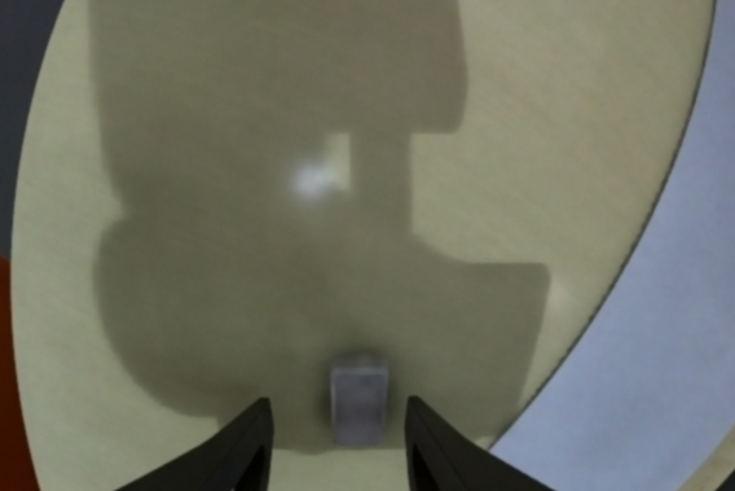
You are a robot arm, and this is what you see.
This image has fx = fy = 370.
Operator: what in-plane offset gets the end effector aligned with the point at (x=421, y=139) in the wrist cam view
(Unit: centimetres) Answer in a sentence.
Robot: Aiming the tool tip at the point at (x=421, y=139) without moving forward requires 1.9 cm right and 7.9 cm up.
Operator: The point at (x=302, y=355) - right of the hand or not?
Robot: no
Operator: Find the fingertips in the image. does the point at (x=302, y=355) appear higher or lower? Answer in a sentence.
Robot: The point at (x=302, y=355) is higher in the image.
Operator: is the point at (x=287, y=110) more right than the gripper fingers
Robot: no
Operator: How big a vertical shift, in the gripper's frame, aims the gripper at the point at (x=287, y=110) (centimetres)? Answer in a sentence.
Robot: In the wrist camera image, the vertical offset of the point at (x=287, y=110) from the gripper's pointing line is 8.6 cm up.
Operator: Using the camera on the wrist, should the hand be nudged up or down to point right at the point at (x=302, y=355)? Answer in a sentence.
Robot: The gripper, to aim squarely at the point at (x=302, y=355), must move in the image up.
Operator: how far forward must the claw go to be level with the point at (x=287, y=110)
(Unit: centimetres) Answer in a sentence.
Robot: The forward distance from the fingertips along the approach axis to the point at (x=287, y=110) is 0.9 cm.
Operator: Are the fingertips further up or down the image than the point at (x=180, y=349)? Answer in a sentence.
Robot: The fingertips are further down in the image.
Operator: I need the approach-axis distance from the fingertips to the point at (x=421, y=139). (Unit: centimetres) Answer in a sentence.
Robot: Looking down the gripper's axis, the fingertips are behind the point at (x=421, y=139) by 0.9 cm.
